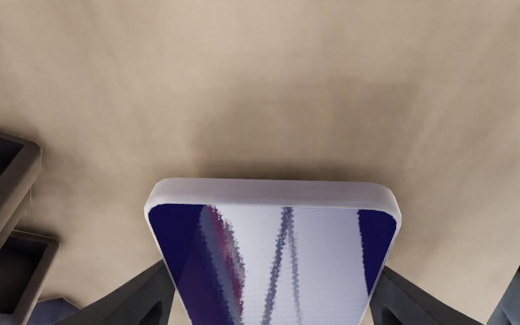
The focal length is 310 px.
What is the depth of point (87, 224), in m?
0.117
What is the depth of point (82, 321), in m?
0.068
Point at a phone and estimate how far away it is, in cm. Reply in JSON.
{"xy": [200, 229], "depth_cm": 8.9}
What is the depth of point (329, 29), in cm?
6.7
